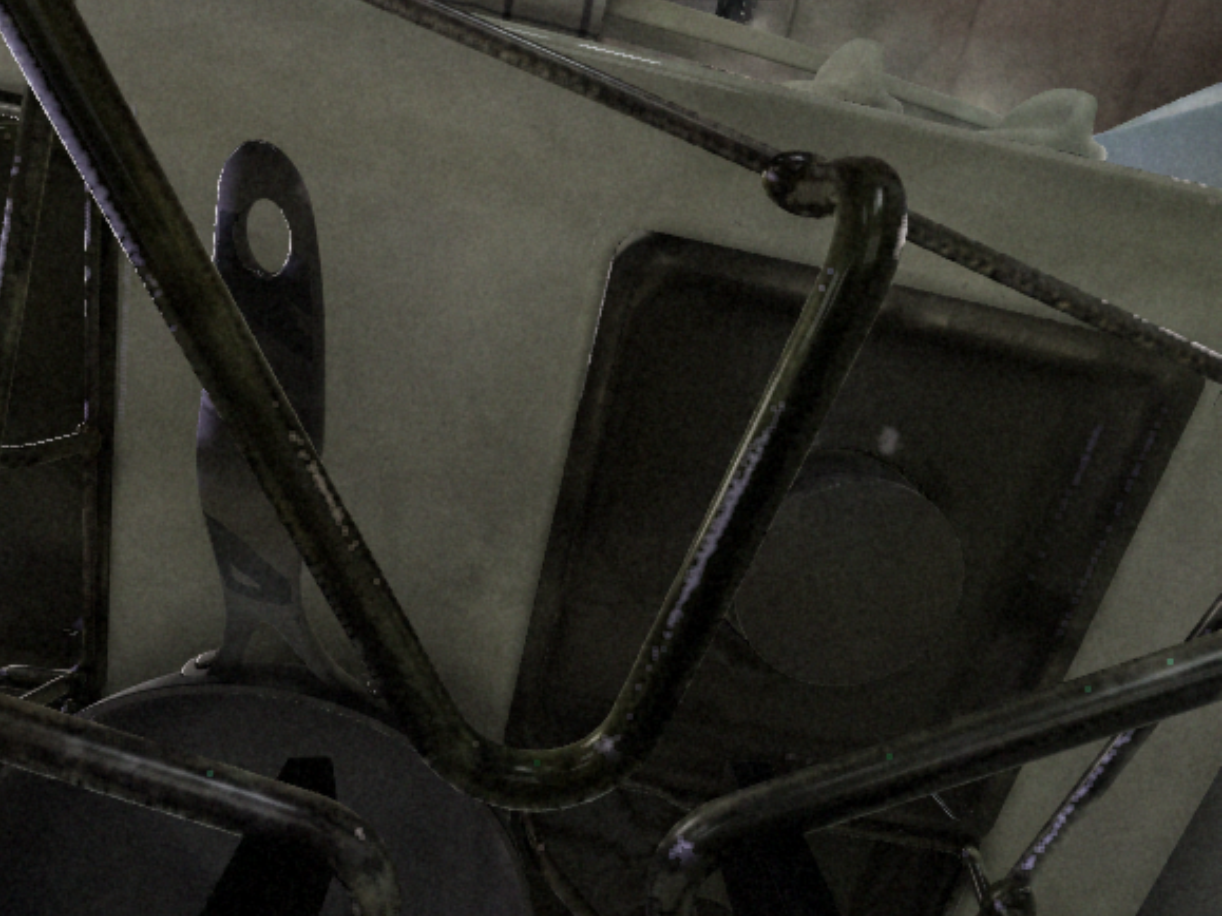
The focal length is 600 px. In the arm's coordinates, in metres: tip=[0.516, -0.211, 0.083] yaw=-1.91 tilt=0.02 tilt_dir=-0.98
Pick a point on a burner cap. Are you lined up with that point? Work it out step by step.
Burner cap: at (874, 554)
Spot straight below the gripper: (534, 511)
Error right in the picture ≈ 0.126 m
Error up in the picture ≈ -0.013 m
Picture right, in the arm's axes = (cos(yaw), sin(yaw)) = (cos(-1.91), sin(-1.91)) = (-0.333, -0.943)
Picture up, in the arm's axes = (-sin(yaw), cos(yaw)) = (0.943, -0.333)
Move = error right × picture right + error up × picture up = 0.126 × (-0.333, -0.943) + (-0.013) × (0.943, -0.333) = (-0.054, -0.114) m
Target = tip + move = (0.516, -0.211) + (-0.054, -0.114) = (0.462, -0.325) m
Distance to move = √((-0.054)² + (-0.114)²) = 0.126 m
Lined up (within 0.02 m)? 0.126 ≥ 0.02, so no
